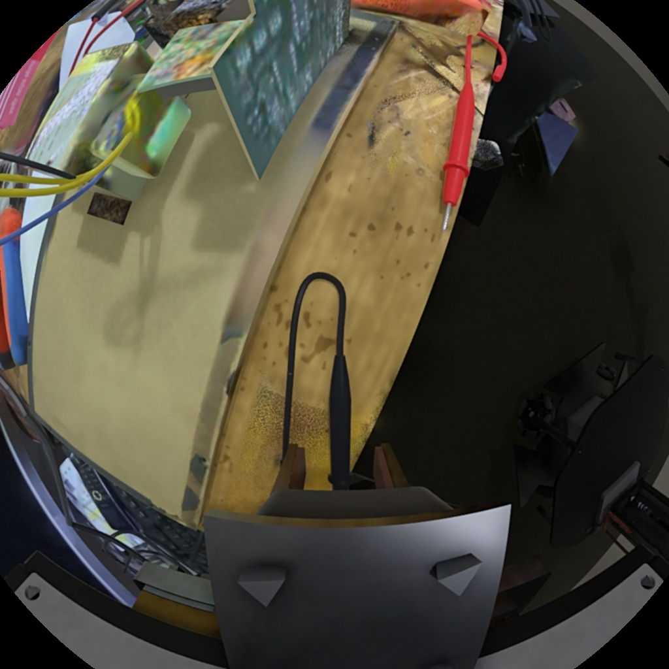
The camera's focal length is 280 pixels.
How far in front of the tool tip does the red multimeter probe near x=464, y=129 sit along the gripper's pointing direction, ignoring sideways offset? Answer in centimeters.
=> 1.7
To center the gripper on the beige rectangular board near x=205, y=100, go left or right?
=> left
Give me the depth of the black multimeter probe near x=342, y=482. Answer in centimeters.
=> 13.7
